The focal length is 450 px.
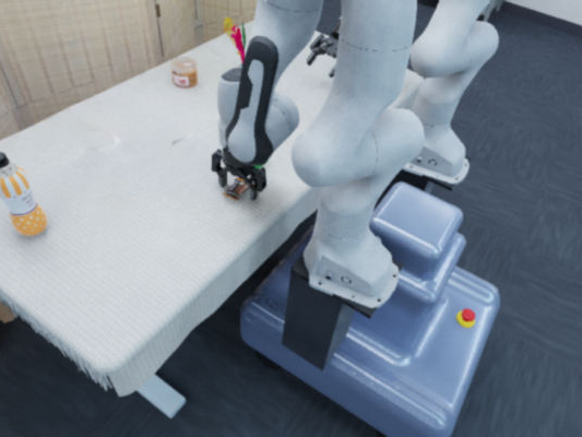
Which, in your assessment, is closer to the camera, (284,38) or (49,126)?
(284,38)

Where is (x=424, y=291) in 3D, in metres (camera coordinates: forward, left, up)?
(1.139, -0.339, -0.185)

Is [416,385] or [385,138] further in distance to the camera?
[416,385]

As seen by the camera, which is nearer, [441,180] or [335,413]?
[441,180]

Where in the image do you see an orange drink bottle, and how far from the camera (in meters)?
(14,184), 0.926 meters

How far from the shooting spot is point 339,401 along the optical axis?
4.600 ft

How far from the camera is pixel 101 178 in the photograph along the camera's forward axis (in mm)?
1177

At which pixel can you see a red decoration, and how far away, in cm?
[238,43], 147.9 cm

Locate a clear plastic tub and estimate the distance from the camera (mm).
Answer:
[178,77], 1452 mm

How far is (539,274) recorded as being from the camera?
1.99m

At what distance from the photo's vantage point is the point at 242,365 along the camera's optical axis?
1.62 metres

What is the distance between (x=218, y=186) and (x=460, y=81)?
675 mm

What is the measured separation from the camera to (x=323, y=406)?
153.7cm

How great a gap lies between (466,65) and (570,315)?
133.5cm

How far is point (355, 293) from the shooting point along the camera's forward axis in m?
0.98

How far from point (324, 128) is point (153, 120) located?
792mm

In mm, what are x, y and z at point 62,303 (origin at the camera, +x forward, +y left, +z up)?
(931, 455, -169)

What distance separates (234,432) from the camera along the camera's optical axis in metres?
1.47

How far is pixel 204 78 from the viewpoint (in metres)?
1.54

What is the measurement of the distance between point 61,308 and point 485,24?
1.15 meters
